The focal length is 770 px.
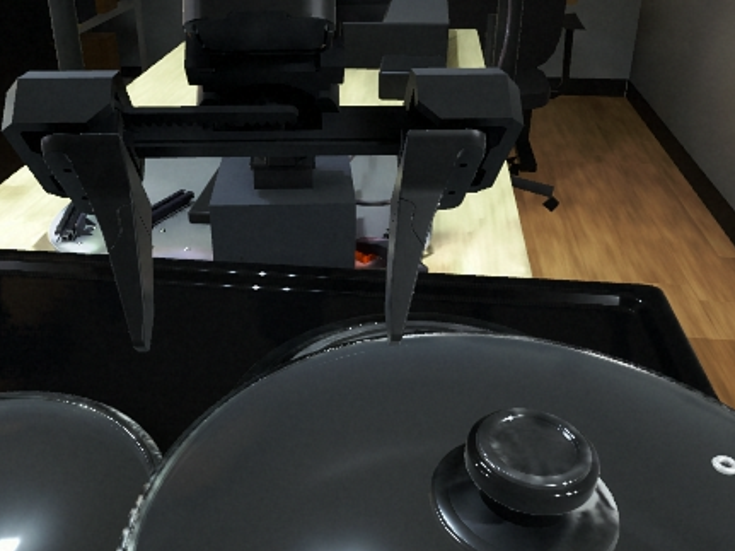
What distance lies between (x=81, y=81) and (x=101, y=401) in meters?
0.249

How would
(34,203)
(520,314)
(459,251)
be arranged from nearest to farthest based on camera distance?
1. (520,314)
2. (459,251)
3. (34,203)

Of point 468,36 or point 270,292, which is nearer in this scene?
point 270,292

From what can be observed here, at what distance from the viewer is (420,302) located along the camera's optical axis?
1.869ft

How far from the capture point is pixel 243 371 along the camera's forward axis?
492 millimetres

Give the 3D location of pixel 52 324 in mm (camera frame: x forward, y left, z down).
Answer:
(535, 222, 35)

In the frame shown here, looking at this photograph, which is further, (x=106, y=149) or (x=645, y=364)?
(x=645, y=364)

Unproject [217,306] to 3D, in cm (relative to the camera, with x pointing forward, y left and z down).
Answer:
(56.1, 11.0, 2.2)

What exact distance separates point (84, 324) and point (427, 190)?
34.4cm

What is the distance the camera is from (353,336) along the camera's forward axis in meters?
0.512

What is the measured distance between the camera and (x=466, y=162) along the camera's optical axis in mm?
287

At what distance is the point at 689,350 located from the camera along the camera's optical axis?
0.507 meters

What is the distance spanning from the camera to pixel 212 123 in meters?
0.290

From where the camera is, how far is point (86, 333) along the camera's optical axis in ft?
1.728

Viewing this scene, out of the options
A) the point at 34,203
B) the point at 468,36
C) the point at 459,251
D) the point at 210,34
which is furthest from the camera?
the point at 468,36

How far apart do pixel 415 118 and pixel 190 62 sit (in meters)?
0.089

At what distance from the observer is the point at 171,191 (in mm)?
953

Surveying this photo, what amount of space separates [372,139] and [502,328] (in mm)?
263

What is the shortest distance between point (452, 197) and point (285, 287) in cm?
28.9

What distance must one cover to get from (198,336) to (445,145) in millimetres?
303

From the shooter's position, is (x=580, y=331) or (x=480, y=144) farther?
(x=580, y=331)

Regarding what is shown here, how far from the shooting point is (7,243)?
84.2cm

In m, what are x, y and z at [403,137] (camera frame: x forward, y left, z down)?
(0.294, -0.014, -0.053)
